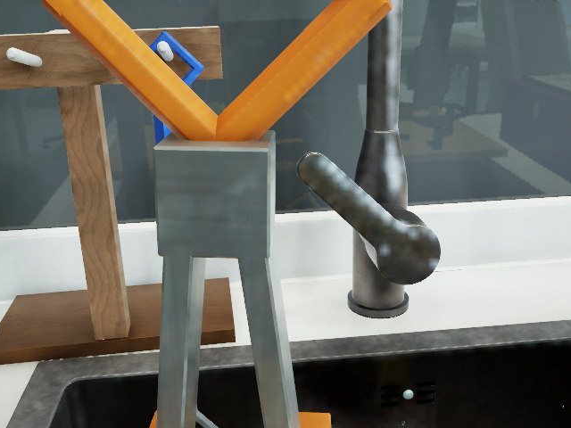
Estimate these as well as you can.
1. Which is the more distant of the point at (309, 166) and the rack at (126, 319)?
The rack at (126, 319), I'd say.
2. For this image, determine the depth of the faucet handle at (397, 252). A rough figure will do.
0.39 meters from the camera.
3. What's the camera depth reading for the point at (91, 274)? A rough figure will do.
That's 0.41 meters.
4. Need depth of the point at (361, 302) from the camera. A rough figure will do.
Estimated at 0.47 meters.
